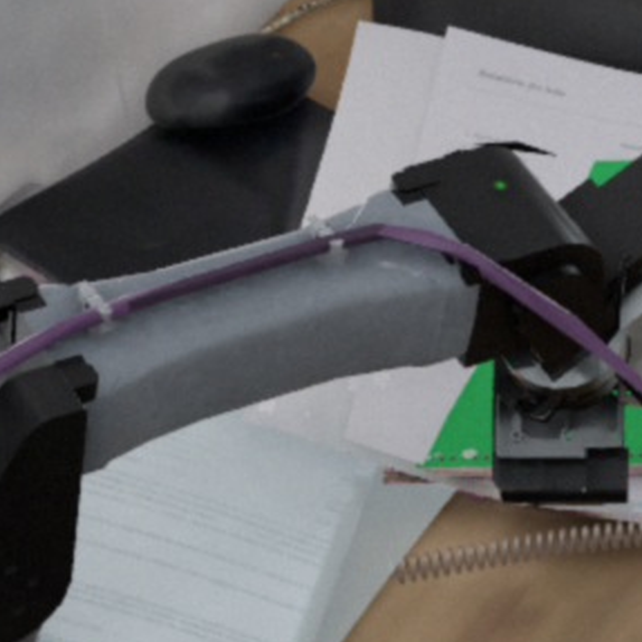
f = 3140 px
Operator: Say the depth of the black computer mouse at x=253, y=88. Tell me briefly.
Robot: Around 182 centimetres.
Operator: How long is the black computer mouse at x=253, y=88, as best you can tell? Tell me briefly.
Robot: Somewhere around 10 centimetres.
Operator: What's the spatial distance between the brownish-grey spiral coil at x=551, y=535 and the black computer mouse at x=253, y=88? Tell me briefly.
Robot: About 34 centimetres.
